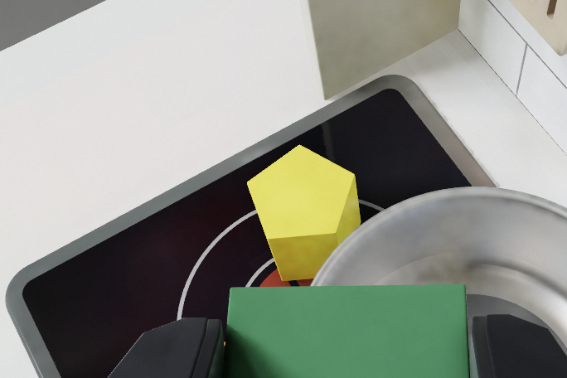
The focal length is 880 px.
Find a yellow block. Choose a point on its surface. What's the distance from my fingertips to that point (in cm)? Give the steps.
Where the fingertips would meet: pixel (349, 362), depth ~ 14.6 cm
Yellow block: pixel (323, 204), depth ~ 31.6 cm
Ahead = object depth - fingertip depth = 31.6 - 14.6 = 17.0 cm
Right of the fingertips ~ -1.8 cm
Down from the fingertips ~ -3.3 cm
Distance = sqrt(ahead**2 + right**2 + down**2) = sqrt(17.0**2 + (-1.8)**2 + (-3.3)**2) = 17.4 cm
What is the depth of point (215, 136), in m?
0.381
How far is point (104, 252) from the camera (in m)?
0.354
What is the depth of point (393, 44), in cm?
38.2
